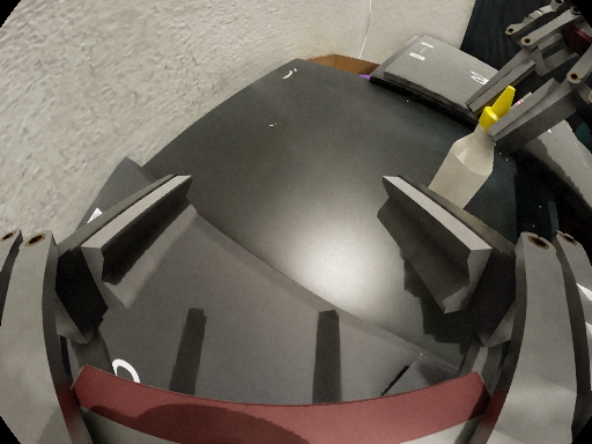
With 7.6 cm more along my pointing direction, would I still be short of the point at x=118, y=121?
Yes

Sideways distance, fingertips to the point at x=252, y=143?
Roughly 4.4 cm to the left for the point at x=252, y=143.

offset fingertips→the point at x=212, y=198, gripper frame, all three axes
Shift 7.9 cm to the left, 4.6 cm down and 11.4 cm forward.

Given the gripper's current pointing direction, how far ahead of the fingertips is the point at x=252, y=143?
I'd say 18.1 cm.

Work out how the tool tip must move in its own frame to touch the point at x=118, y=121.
The fingertips will meet the point at x=118, y=121 after a gripper-frame move of 21.7 cm to the left, 4.9 cm up and 15.5 cm forward.

